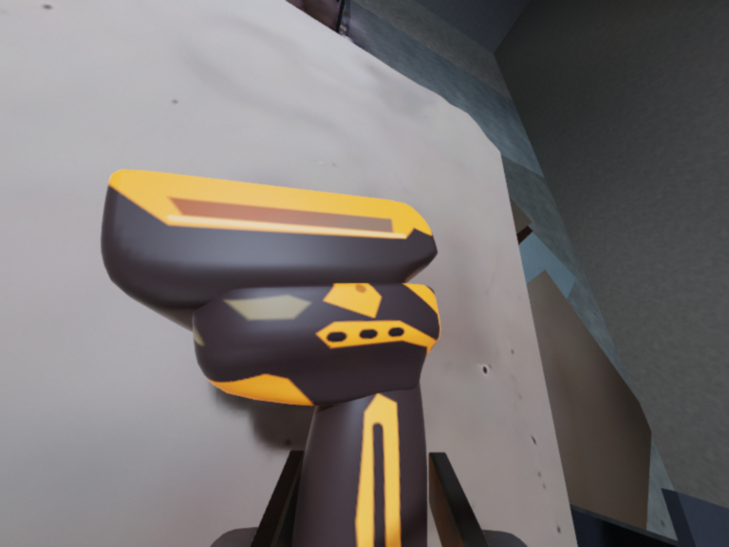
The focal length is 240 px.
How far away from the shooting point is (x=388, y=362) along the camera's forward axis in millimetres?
90

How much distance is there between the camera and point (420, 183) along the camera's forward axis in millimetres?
349

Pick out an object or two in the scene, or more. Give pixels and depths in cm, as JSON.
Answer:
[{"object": "cordless drill", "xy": [355, 340], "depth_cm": 8.1}]

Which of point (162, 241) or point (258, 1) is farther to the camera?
point (258, 1)

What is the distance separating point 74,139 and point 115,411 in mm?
218

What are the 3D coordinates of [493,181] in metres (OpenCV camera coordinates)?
(0.238, -0.169, 0.439)

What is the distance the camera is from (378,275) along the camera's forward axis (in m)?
0.092

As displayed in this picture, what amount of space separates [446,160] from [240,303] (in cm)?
42.9

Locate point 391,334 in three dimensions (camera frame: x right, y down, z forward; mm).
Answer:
(10, 22, 86)

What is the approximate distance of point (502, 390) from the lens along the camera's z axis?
24.5cm

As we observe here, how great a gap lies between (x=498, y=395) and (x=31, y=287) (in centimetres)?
37.2

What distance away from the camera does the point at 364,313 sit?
3.33 inches

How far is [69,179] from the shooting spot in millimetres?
180

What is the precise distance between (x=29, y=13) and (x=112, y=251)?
0.384 metres

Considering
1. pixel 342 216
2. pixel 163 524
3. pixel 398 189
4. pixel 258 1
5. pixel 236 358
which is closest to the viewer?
pixel 236 358

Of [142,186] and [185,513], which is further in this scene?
[185,513]

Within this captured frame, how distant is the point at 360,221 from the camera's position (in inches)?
3.83

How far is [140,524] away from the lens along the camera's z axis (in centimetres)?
12.4
